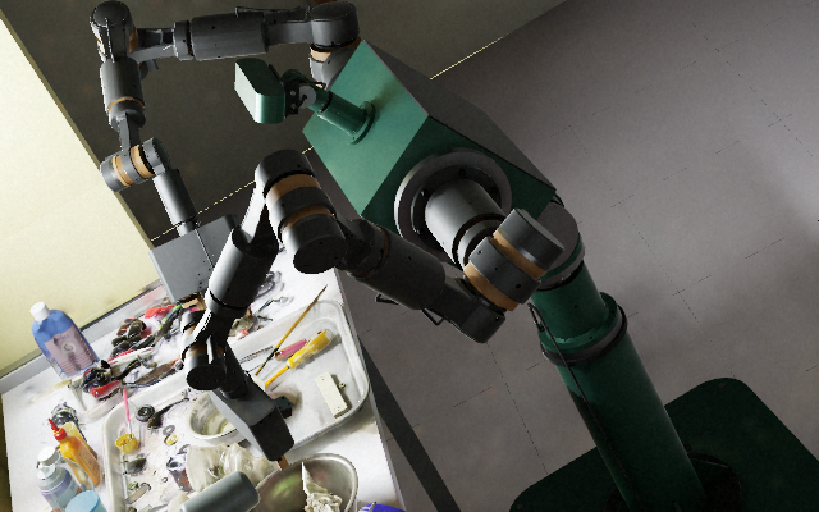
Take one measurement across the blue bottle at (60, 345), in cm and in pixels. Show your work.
True span ≈ 7.6 cm
Edge pixels: (45, 356), (81, 332)
Span in the image = √((81 − 45)² + (356 − 332)²) = 43 px
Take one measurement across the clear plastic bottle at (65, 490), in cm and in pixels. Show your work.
True span ≈ 5.9 cm
Edge pixels: (53, 498), (89, 477)
Span in the image = √((89 − 53)² + (498 − 477)²) = 42 px
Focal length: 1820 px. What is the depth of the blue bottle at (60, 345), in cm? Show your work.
Depth = focal length × true span / span in the image = 1820 × 7.6 / 43 = 321.7 cm
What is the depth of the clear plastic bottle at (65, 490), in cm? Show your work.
Depth = focal length × true span / span in the image = 1820 × 5.9 / 42 = 255.7 cm
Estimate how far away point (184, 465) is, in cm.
278.7
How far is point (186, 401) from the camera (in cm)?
301.1
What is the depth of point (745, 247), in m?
4.01
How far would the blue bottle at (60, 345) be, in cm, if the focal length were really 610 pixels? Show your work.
Depth = focal length × true span / span in the image = 610 × 7.6 / 43 = 107.8 cm
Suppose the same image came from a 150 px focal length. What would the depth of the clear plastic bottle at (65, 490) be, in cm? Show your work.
Depth = focal length × true span / span in the image = 150 × 5.9 / 42 = 21.1 cm
